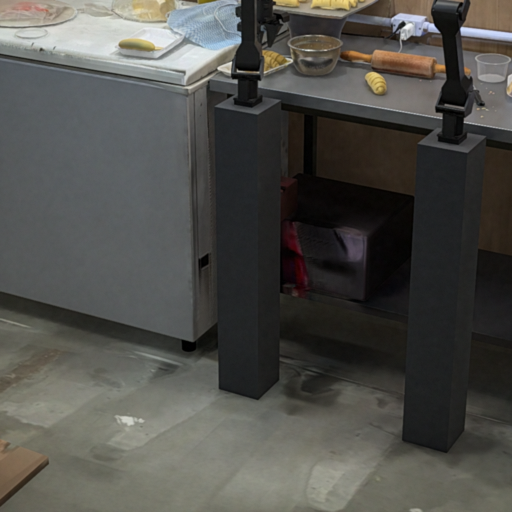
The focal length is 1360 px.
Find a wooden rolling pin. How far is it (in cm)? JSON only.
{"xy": [405, 66], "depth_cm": 408.2}
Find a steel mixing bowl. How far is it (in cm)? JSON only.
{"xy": [321, 56], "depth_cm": 406.0}
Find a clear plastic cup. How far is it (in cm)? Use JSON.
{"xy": [494, 66], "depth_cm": 401.9}
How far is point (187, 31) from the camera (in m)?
4.21
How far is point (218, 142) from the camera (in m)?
3.90
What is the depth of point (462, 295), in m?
3.75
